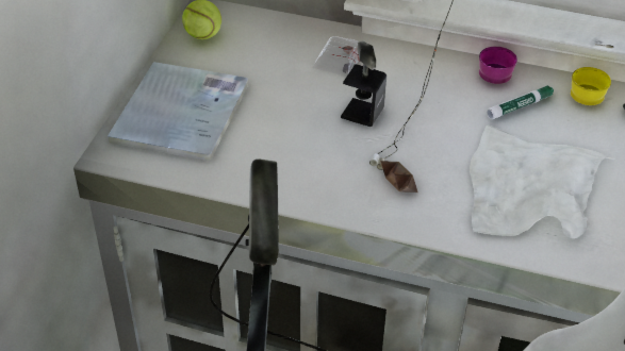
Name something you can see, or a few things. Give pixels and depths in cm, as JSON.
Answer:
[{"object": "pale blue book", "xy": [196, 101], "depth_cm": 148.3}, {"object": "black clamp", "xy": [362, 77], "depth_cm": 143.9}]

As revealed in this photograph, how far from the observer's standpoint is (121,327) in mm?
1675

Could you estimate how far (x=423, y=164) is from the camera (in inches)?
55.48

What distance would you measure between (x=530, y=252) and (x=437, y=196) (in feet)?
0.510

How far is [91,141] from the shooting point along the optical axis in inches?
56.48

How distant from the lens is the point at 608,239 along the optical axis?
130.5 centimetres

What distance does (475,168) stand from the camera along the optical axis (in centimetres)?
139.6

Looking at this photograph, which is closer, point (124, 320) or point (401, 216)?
point (401, 216)

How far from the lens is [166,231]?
4.808 feet

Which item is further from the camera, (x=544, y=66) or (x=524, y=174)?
(x=544, y=66)

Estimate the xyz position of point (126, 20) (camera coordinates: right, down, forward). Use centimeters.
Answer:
(-27.7, -23.0, 146.8)

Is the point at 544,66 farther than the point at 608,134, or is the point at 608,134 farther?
the point at 544,66

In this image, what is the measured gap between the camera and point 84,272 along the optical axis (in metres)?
1.508

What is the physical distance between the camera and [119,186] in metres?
1.393

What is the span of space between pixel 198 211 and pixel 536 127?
52.1 centimetres

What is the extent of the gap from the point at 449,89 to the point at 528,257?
1.178ft

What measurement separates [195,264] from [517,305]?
49.6 cm

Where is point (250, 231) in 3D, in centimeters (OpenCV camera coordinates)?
(-7.5, 6.8, 119.0)
